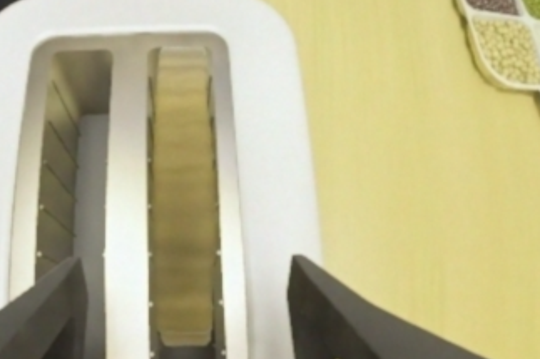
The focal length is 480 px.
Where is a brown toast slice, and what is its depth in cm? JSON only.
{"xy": [193, 251], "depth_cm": 10.8}
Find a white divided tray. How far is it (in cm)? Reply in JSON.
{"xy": [534, 27], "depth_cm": 39.3}
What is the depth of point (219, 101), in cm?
18.1
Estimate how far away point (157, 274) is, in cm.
10.7
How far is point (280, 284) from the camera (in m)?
0.153
